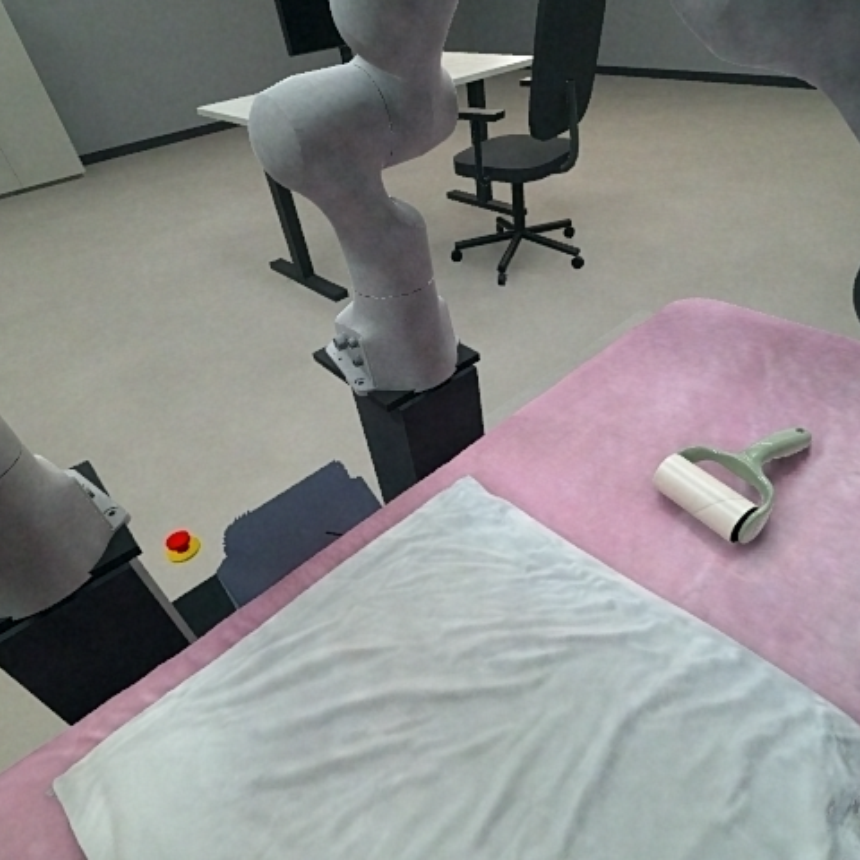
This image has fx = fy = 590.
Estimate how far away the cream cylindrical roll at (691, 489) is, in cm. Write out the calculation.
Physical span ≈ 9.6 cm
Endpoints: (658, 467), (737, 520)
Span in the image = √((737 - 658)² + (520 - 467)²) = 95 px
Depth = focal length · physical span / span in the image = 590 · 9.6 / 95 = 59.6 cm
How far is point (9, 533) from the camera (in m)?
0.549
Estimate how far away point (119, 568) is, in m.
0.630
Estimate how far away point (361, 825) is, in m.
0.421
